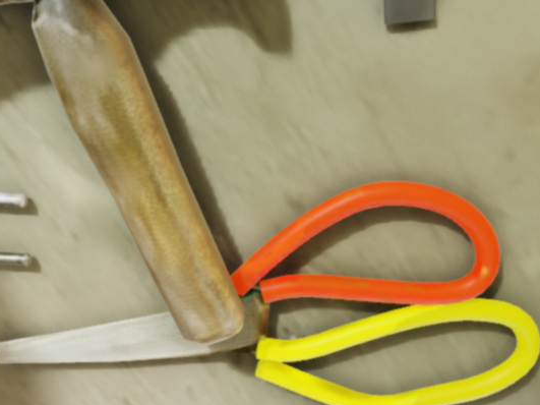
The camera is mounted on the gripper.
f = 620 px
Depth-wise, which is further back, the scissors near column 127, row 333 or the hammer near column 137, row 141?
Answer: The scissors
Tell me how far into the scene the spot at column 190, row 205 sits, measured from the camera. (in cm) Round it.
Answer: 21 cm
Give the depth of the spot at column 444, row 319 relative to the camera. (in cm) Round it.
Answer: 25 cm
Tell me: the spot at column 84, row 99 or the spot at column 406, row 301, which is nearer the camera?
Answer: The spot at column 84, row 99
